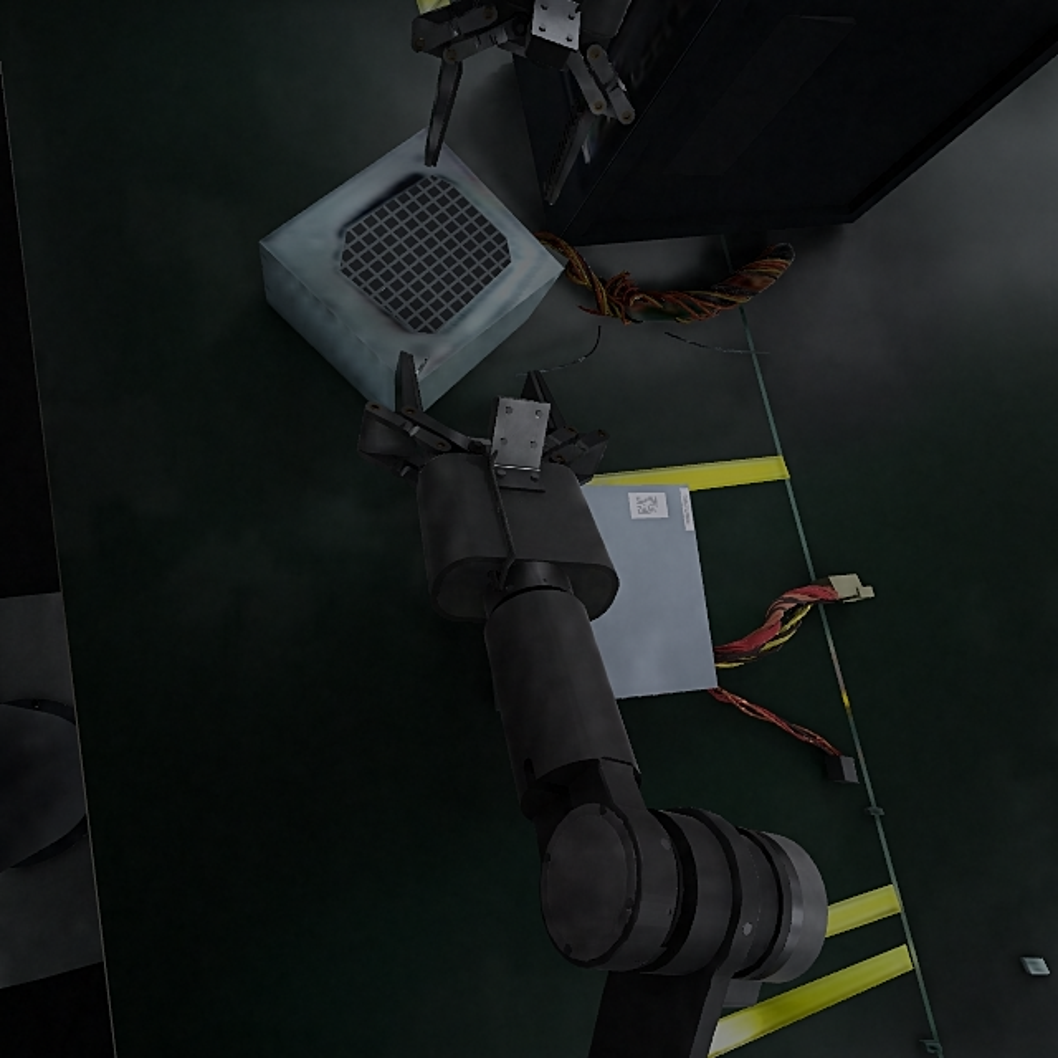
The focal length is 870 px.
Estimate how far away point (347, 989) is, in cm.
57.4
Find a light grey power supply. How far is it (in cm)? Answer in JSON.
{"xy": [427, 257], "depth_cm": 62.1}
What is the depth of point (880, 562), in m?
0.80
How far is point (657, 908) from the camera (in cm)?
28.6
